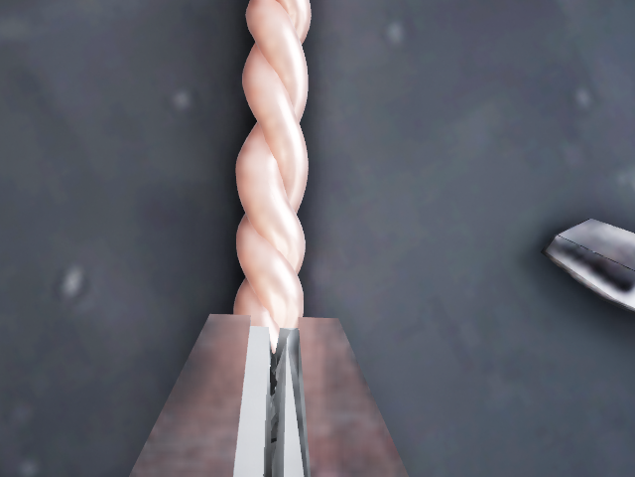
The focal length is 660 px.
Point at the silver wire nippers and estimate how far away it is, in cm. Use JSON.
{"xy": [594, 269], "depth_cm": 11.2}
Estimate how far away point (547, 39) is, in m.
0.121
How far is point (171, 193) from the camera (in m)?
0.114
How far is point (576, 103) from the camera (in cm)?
12.1
